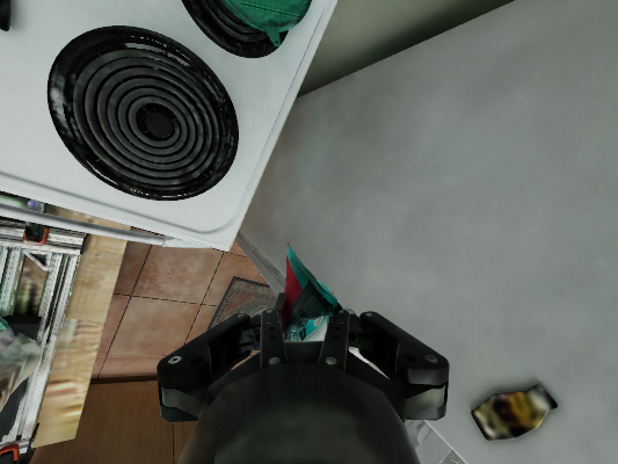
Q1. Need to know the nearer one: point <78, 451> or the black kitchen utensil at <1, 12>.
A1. The black kitchen utensil at <1, 12>.

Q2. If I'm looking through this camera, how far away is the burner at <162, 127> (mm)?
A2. 366mm.

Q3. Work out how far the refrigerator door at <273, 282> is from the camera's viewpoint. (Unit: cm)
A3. 72.4cm.

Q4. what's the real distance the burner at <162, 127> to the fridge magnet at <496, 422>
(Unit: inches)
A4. 23.3in.

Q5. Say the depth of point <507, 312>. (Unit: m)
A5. 0.282m.

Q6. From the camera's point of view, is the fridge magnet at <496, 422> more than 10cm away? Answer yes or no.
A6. Yes.

